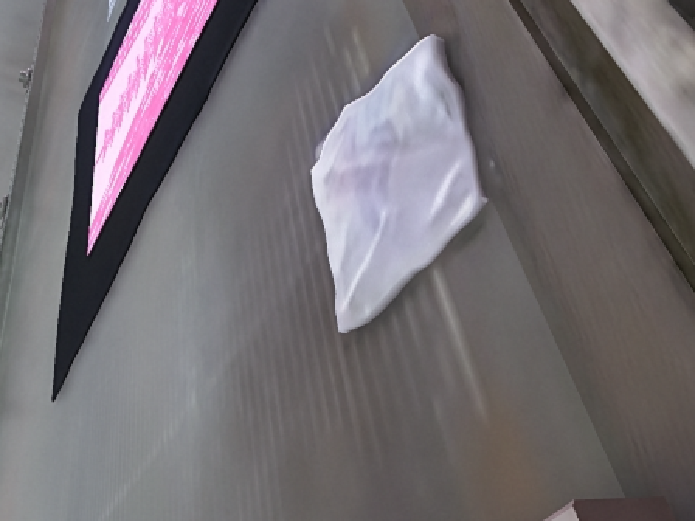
**Between the white rag at [388, 154] and the point at [605, 376], which is at greater depth?**
white rag at [388, 154]

**I want the depth gap: how far behind the point at [138, 447] is the black fabric panel at [157, 92] in millimetres? Digits only.**
194

**Determine whether the point at [228, 357] is positioned at a distance of less than 900 mm from the camera.**
Yes.

**Looking at this photo, what's the depth of the point at [267, 337] in millimetres? Digits only.**
367

**Say how far the white rag at [388, 154] is from the black fabric panel at [157, 92]. [millimetres] Digits only.**
478

**Is it the point at [245, 414] or the point at [427, 104] that's farther from the camera?**
point at [245, 414]

**Estimate how far from the lens the point at [154, 343] is. [millimetres] Digits only.**
535

